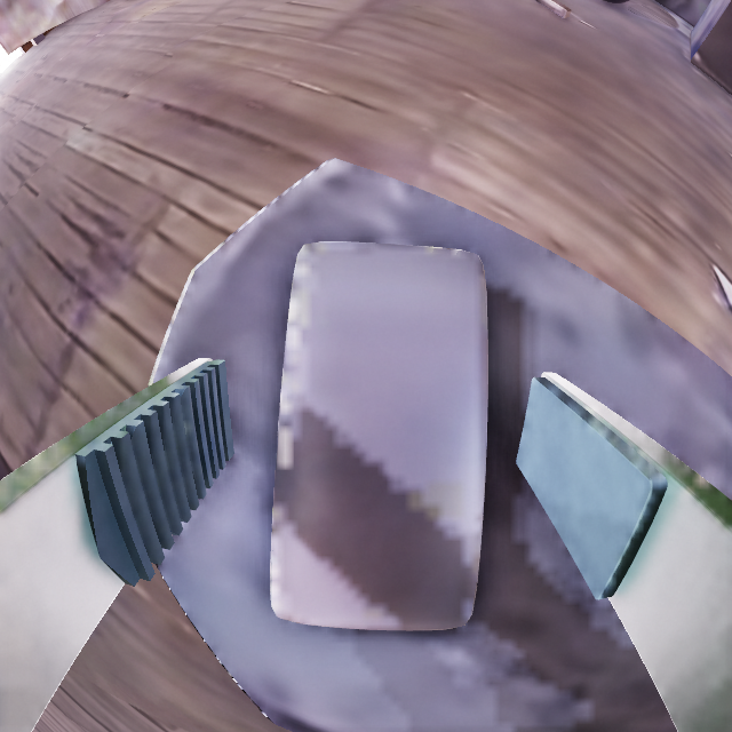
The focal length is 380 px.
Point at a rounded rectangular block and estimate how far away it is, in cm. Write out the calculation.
Pixel: (412, 387)
Endpoints: (278, 430), (487, 443)
Size in the image = √((487 - 278)² + (443 - 430)²) = 209 px
Actual size ≈ 5.1 cm
Distance = focal length · actual size / size in the image = 380 · 5.1 / 209 = 9.3 cm
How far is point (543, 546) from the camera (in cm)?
9.2
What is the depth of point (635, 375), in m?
0.102
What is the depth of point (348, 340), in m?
0.092
